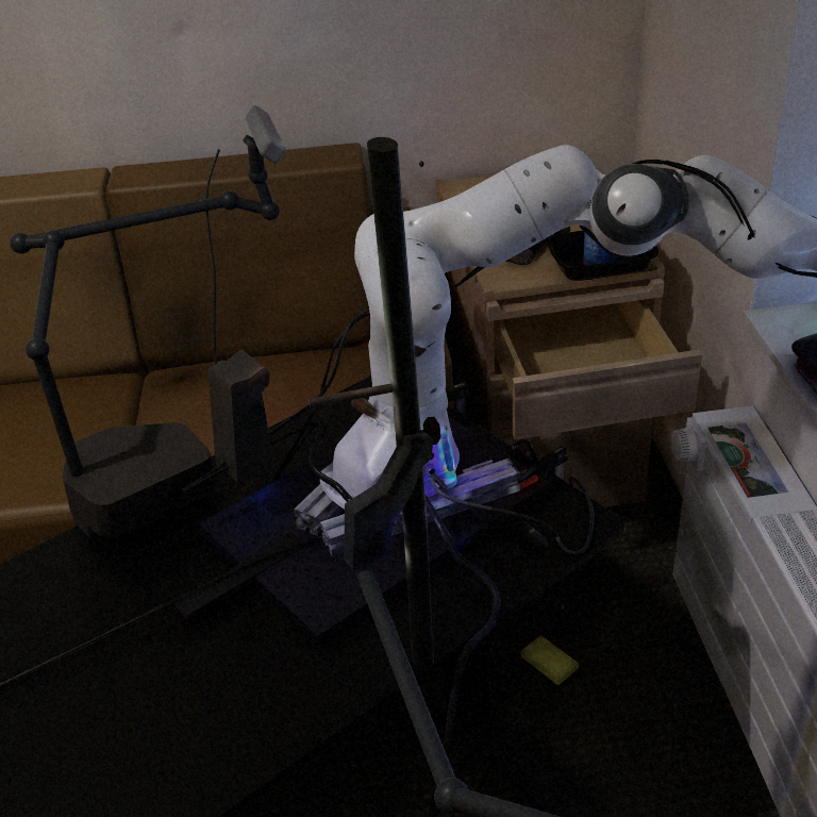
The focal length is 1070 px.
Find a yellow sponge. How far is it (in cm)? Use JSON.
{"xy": [542, 657], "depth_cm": 235.7}
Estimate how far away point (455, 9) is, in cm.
241.0
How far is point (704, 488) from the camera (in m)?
2.066
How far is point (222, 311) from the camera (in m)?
2.548
